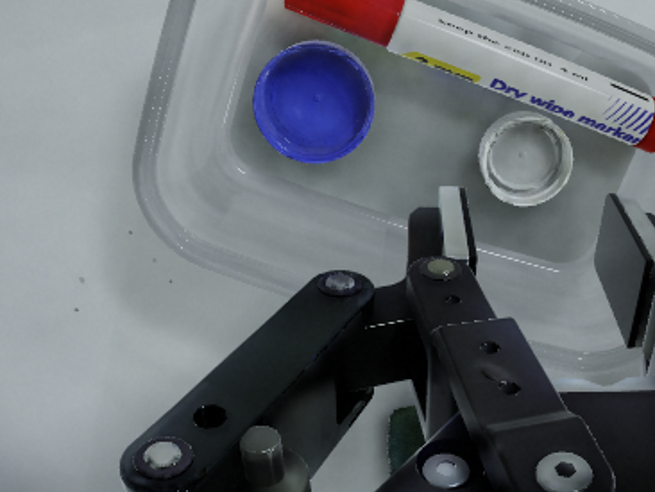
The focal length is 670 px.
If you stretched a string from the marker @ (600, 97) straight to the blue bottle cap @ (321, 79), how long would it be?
9.3 centimeters
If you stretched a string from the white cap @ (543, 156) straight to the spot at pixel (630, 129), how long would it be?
3.4 centimeters
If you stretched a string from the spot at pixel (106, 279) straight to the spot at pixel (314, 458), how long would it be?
18.6 centimeters
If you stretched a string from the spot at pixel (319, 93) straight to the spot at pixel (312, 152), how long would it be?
2.1 centimeters
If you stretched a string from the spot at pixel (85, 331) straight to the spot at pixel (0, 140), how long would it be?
8.9 centimeters
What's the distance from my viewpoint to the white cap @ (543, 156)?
22.5 centimeters
